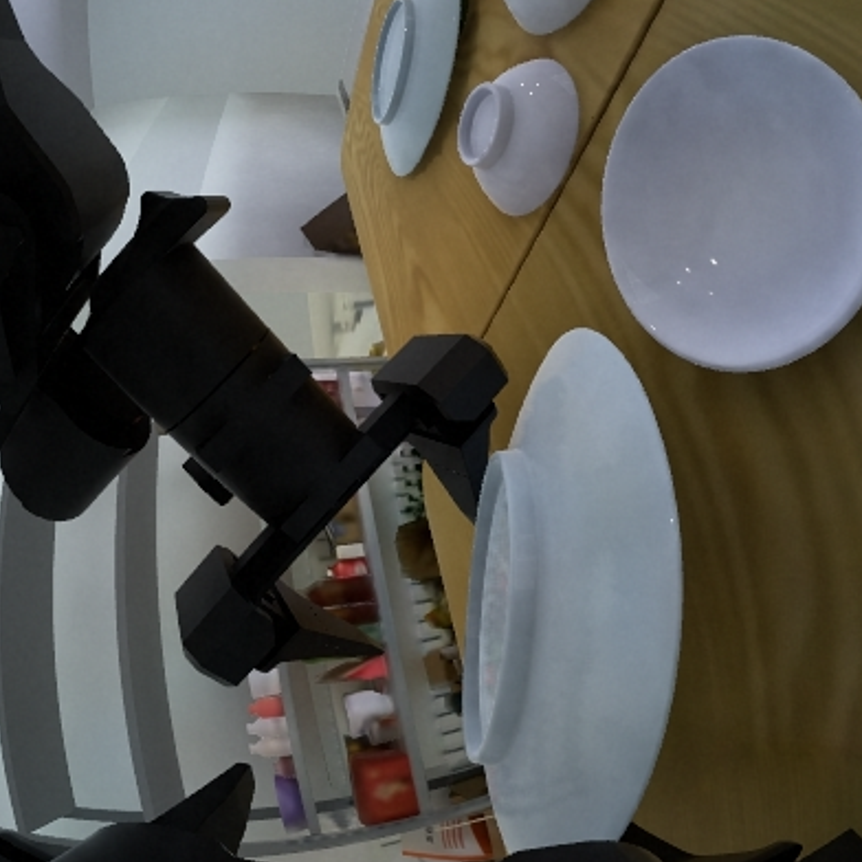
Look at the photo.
side-to-side offset of the spot at pixel column 542, row 5 from fingertips
In centimetres, please. Just the number. Use signs: + is right.
7.0
Please check if the fingers are aligned to the spot at pixel column 427, row 412 within 4.5cm. (yes/no)
No
How far is the spot at pixel column 542, row 5 in front of your fingers, counting only the direction they point (centimetres)? Just the number.
5.0
For the tool to point directly at the spot at pixel column 326, row 418, does it move up or down in the camera picture?
up
quick check: the spot at pixel column 326, row 418 left or right of the tool tip
left
What is the distance between the camera and the spot at pixel column 326, row 418 (centimetres)? Just the number.
16.9
